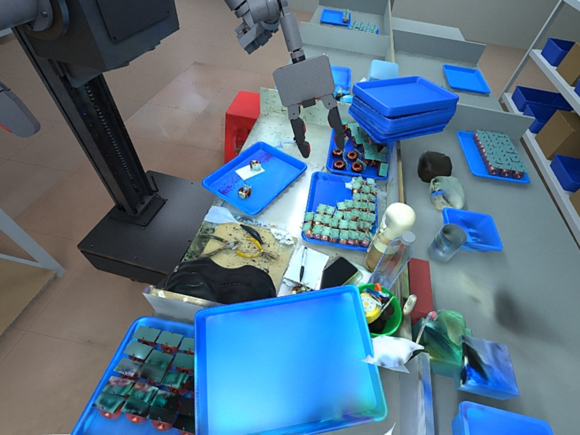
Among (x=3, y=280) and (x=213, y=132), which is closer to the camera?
(x=3, y=280)

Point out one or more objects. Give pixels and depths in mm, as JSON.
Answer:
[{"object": "white notepad", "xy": [315, 270], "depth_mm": 842}, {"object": "blue tray", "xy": [225, 177], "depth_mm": 1085}, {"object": "cup", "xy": [445, 240], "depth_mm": 823}, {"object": "clear bottle", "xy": [387, 263], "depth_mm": 673}, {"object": "beige mat", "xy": [277, 268], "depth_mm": 849}]

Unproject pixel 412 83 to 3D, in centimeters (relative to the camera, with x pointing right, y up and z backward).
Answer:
(51.6, 56.5, -118.7)

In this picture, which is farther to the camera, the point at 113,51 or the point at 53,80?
the point at 53,80

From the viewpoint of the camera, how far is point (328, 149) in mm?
1241

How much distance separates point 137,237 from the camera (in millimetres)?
1286

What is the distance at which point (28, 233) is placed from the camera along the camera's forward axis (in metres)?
1.749

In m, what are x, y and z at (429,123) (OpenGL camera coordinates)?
(0.521, 0.352, -1.051)

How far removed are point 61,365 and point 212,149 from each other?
163.0cm

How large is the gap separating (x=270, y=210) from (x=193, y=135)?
176.2 centimetres

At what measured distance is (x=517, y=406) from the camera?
0.648 meters

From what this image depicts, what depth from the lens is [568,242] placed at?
3.203ft

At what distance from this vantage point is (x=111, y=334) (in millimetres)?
1410

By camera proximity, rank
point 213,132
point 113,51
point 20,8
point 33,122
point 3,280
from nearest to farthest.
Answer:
point 33,122 → point 20,8 → point 113,51 → point 3,280 → point 213,132

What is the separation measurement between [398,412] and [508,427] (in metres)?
0.230

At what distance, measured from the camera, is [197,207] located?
1.415 meters

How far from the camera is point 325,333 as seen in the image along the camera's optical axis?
1.995ft

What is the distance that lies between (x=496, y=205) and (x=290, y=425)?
3.460 feet
